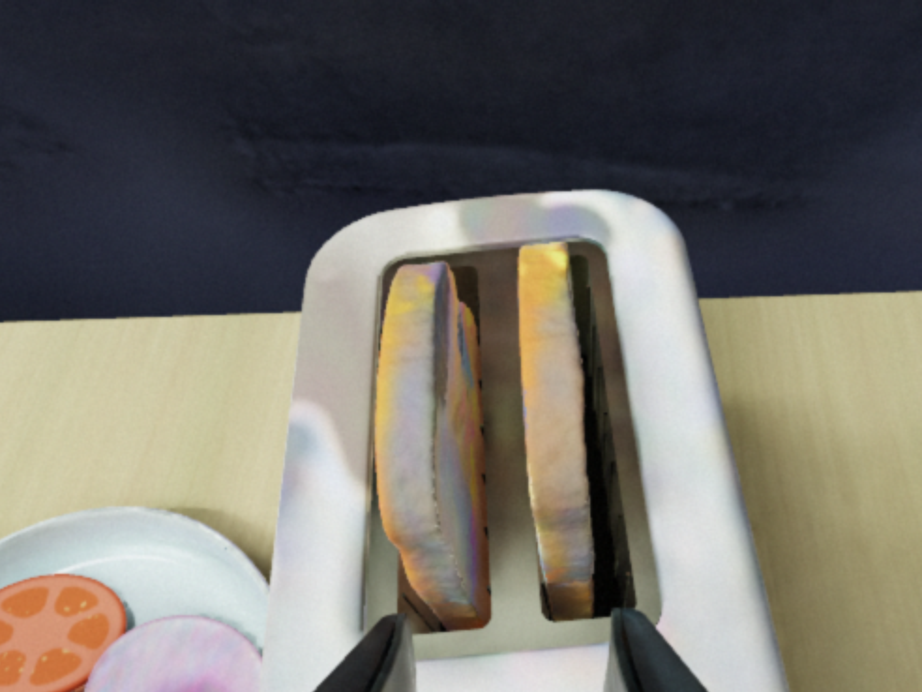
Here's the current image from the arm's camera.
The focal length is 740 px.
Prompt: what sideways move puts the gripper in line with the bread slice @ (574, 597)? Measure in centimetres. Roughly is fine.
Response: 2 cm to the right

Prompt: How much lateral travel brings the tool tip in line with the tomato slice @ (19, 647)? Measure in centimetres. Roughly is fine.
Response: 22 cm to the left

